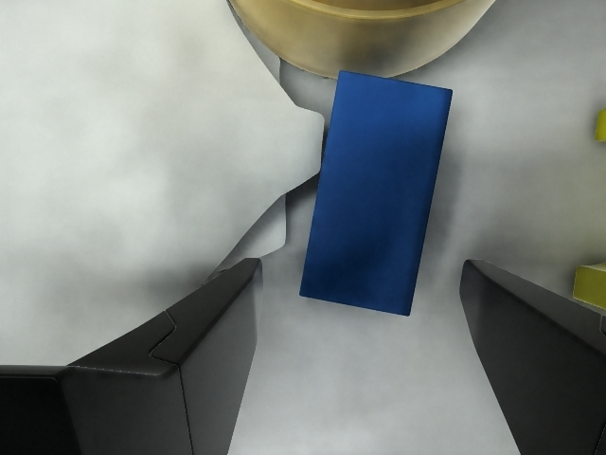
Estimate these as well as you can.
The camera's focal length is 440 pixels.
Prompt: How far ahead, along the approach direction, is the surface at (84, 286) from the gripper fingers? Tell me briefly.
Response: Roughly 0.7cm ahead of the tips.

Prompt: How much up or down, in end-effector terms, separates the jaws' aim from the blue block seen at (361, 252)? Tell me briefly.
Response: I'd say 0.5cm up.

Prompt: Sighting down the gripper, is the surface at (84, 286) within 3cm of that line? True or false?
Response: False.

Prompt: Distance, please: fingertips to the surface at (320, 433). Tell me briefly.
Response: Around 6.8cm to the surface at (320, 433).

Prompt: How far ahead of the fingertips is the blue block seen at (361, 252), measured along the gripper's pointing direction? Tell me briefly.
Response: About 0.5cm.

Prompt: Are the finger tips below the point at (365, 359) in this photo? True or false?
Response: False.

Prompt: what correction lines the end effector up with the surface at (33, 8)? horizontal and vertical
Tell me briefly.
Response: 8.5cm to the left and 6.3cm up, roughly.

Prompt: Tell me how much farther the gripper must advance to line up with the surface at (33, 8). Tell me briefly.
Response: 2.6cm more.

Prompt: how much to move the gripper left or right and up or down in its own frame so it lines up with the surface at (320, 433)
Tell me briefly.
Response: Go 0.9cm to the left and 6.6cm down.

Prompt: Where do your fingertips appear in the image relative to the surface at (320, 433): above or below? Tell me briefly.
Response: In the image, the fingertips are above the surface at (320, 433).

